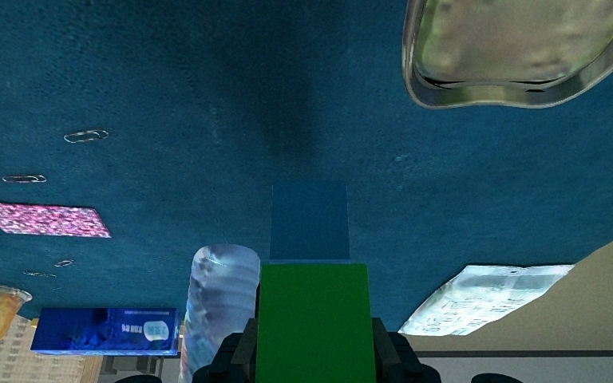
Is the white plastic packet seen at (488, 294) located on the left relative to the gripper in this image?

Nope

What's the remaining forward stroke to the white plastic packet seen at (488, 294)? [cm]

Approximately 36.2 centimeters.

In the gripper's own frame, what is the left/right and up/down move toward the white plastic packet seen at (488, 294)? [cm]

20.5 centimeters right; 9.1 centimeters down.

